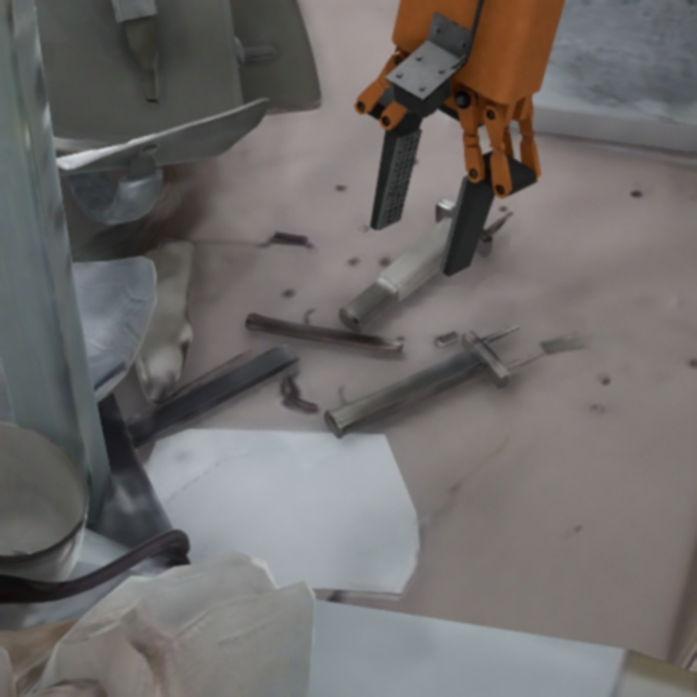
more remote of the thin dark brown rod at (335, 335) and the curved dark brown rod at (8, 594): The thin dark brown rod.
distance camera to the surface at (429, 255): 1.12 m.
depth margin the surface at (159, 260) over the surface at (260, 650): 0.30 m.
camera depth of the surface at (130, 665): 0.81 m.
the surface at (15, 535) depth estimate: 0.95 m.
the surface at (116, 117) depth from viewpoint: 1.14 m.
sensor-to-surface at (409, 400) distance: 1.06 m.
